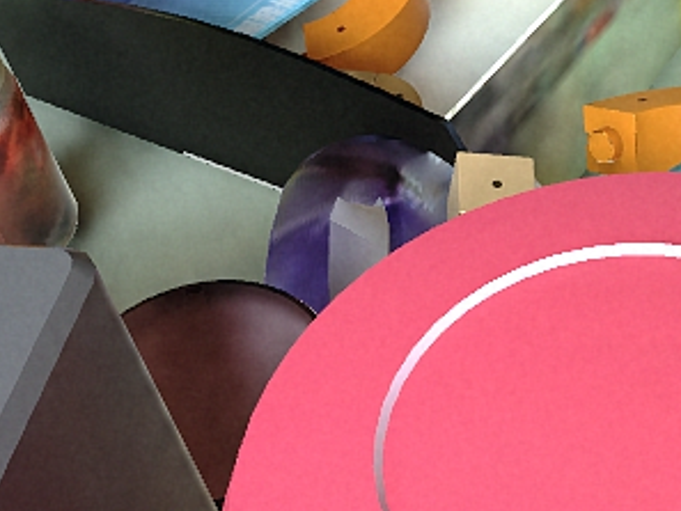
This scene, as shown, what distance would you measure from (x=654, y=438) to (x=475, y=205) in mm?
382

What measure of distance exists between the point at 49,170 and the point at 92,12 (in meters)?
0.083

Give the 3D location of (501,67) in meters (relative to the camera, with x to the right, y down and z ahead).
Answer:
(0.073, -0.085, 0.749)

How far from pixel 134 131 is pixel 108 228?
2.69 inches

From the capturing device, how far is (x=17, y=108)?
2.656 feet

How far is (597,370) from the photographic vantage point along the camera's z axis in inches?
12.82

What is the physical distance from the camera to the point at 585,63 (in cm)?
79.1

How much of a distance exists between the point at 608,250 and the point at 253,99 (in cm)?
48.3

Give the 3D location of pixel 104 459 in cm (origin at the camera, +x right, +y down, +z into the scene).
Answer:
(-5.3, 4.6, 37.5)

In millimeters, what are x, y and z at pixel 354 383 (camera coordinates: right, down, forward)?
(3, 26, 341)

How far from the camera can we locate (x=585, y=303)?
338 mm

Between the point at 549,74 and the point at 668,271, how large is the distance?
441 mm

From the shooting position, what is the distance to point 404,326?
13.71 inches

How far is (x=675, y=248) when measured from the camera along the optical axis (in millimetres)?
341

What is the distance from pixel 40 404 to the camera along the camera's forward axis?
34.7 cm

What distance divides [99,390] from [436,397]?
0.084 metres

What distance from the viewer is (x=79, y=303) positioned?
0.362m

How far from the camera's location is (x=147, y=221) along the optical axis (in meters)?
0.868
